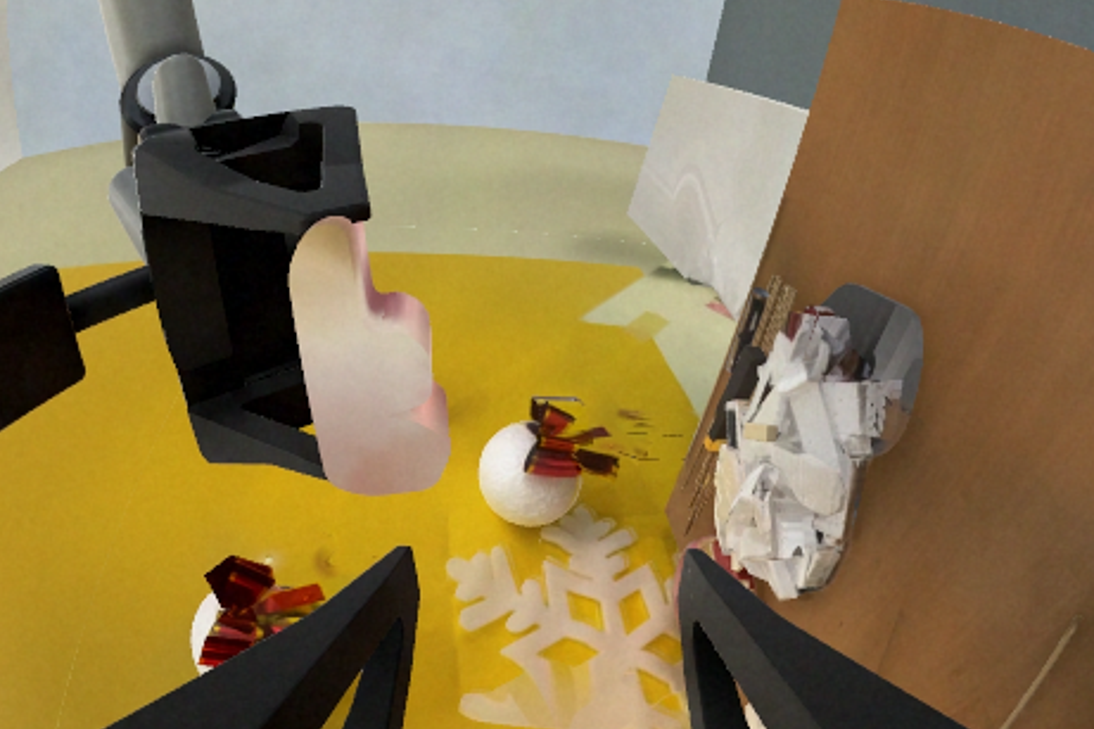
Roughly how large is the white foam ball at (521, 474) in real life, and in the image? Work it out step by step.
True span ≈ 9.5 cm
Edges: (490, 439), (559, 517)
Span in pixels = √((559 − 490)² + (517 − 439)²) = 104 px
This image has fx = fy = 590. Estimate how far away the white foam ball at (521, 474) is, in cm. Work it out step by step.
Depth = focal length × true span ÷ span in pixels = 590 × 9.5 ÷ 104 = 53.9 cm
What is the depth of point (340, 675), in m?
0.075
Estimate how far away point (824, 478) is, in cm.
30.1
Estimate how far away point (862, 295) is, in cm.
29.5
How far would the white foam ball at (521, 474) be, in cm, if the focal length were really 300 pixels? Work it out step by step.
Depth = focal length × true span ÷ span in pixels = 300 × 9.5 ÷ 104 = 27.4 cm
